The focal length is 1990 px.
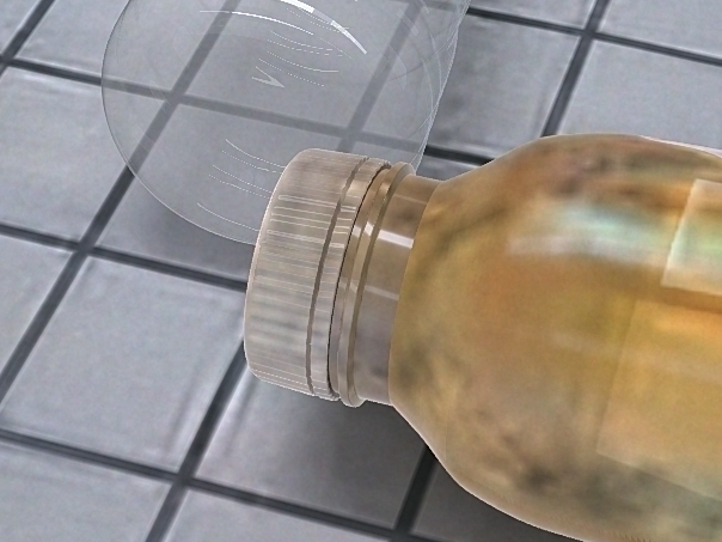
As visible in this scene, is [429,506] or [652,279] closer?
[652,279]

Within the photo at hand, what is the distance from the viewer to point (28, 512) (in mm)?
331

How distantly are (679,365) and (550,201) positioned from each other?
31 millimetres

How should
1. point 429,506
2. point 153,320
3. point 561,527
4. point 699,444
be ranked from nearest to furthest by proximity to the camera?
point 699,444 < point 561,527 < point 429,506 < point 153,320

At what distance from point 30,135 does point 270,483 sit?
0.103m

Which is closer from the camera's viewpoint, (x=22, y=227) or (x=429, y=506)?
(x=429, y=506)

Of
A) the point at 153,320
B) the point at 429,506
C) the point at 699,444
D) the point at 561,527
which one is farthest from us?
the point at 153,320

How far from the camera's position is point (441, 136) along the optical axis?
0.402 m

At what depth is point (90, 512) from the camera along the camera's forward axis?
33.2cm

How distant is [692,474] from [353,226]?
0.211ft

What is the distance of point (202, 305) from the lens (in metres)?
0.367

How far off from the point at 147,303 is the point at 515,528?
0.083 metres

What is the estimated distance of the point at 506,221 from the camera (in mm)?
294

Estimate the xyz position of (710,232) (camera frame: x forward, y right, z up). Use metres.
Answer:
(0.287, 0.050, 0.005)

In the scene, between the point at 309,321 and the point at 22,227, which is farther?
the point at 22,227

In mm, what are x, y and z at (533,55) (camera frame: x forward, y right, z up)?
(422, 36, 45)

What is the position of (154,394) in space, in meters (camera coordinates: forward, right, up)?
(0.351, -0.036, -0.022)

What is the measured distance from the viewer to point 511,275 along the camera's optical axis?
0.290m

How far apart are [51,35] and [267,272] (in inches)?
5.41

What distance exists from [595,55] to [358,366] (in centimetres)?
13.7

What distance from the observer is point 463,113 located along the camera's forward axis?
40.8cm

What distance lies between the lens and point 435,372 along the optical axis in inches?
11.75

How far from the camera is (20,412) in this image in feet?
1.140
